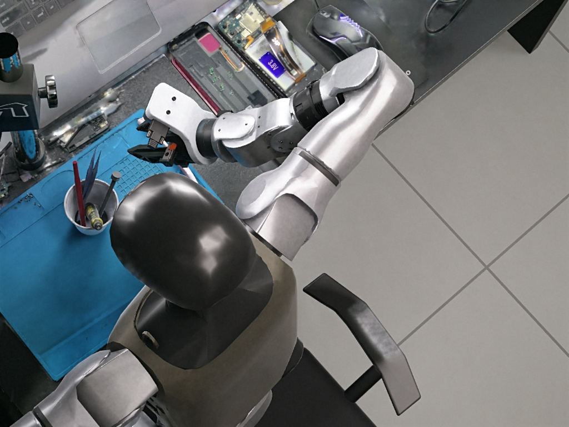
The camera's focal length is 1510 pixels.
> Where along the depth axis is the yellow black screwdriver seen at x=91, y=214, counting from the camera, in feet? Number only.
6.4
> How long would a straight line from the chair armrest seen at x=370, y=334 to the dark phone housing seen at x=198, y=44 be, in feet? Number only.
1.7
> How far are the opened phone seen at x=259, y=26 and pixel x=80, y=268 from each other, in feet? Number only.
1.4
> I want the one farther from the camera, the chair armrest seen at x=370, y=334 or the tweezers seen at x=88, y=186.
chair armrest
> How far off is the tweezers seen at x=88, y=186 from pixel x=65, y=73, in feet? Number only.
0.6
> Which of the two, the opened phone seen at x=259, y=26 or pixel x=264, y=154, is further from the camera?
opened phone seen at x=259, y=26
